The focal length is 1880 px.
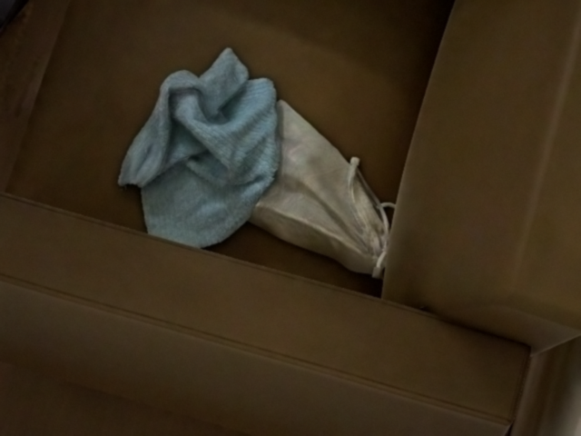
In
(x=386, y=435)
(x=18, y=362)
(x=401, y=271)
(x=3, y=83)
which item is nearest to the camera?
(x=401, y=271)

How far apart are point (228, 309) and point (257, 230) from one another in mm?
279

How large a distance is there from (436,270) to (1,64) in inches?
41.92

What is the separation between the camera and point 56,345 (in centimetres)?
248.7

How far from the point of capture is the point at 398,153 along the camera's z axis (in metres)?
2.496

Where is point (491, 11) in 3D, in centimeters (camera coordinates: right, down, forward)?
(24.5, -25.1, 229.0)

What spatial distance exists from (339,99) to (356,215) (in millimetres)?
166

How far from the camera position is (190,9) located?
2499mm

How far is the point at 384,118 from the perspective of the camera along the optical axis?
249.3 centimetres

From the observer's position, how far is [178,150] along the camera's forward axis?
2.421 metres

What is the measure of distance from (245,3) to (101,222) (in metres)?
0.451

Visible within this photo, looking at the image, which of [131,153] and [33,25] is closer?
[131,153]

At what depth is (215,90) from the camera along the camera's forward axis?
7.918 feet

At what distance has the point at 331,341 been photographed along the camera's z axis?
2167mm

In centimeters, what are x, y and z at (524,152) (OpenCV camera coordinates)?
(26.1, -7.4, 210.2)

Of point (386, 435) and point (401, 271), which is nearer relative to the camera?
point (401, 271)

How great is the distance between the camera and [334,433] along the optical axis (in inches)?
99.24

